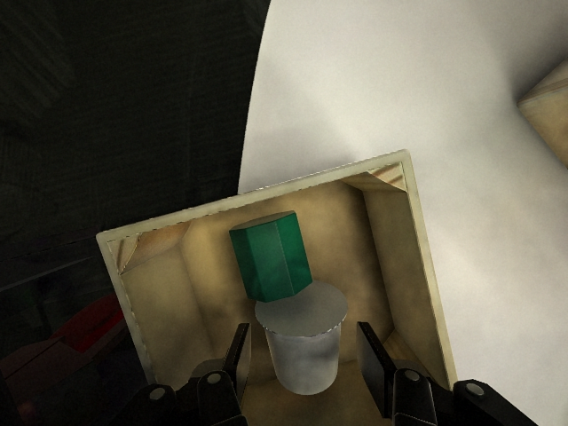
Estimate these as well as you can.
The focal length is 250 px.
measured distance the green block seen at (280,235) to the spot at pixel (163,340): 7.5 cm.
the green block seen at (280,235) depth: 12.0 cm.
the spot at pixel (33,335) depth estimate: 97.4 cm.
the spot at pixel (280,181) depth (from camera): 15.9 cm.
the spot at pixel (515,14) depth value: 14.8 cm.
range to the spot at pixel (238,223): 15.7 cm.
greater camera distance (the spot at pixel (564,387), the spot at pixel (264,229)): The spot at pixel (564,387).
the spot at pixel (163,340) distance to camera: 11.8 cm.
